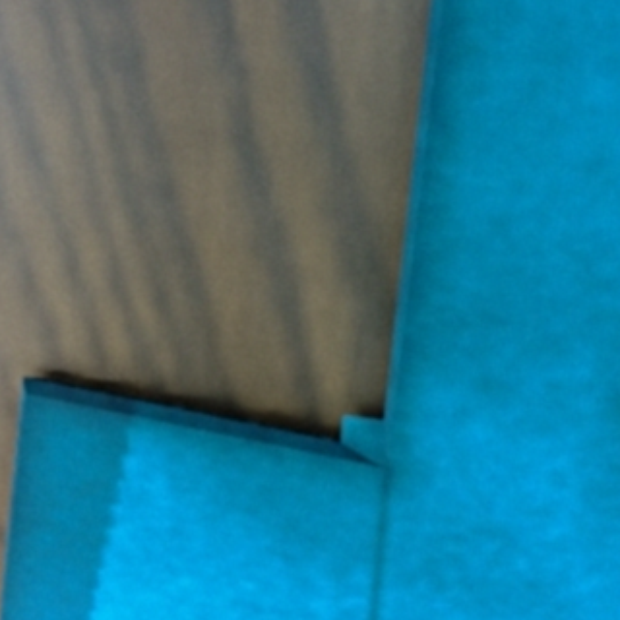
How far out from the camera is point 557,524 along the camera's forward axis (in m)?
0.145

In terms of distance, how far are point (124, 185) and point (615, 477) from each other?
0.244ft

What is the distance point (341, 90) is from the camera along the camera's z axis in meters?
0.123

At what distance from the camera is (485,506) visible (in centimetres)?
14.5

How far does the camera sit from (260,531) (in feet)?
0.503

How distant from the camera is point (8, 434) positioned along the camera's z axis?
0.157 meters

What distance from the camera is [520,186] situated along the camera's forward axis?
120 millimetres

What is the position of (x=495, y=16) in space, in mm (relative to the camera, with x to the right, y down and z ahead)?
(19, -30, 111)

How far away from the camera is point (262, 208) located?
0.132 m

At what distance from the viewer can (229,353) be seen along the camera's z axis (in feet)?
0.473

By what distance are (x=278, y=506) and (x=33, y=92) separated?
64mm

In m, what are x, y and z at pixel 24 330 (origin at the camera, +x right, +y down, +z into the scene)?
(-0.039, 0.003, 0.147)

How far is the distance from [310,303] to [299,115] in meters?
0.025

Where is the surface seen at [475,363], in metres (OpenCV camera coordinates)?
(0.021, 0.007, 0.133)

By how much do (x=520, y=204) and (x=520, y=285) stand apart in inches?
0.42

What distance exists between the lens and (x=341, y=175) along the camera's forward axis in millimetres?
128
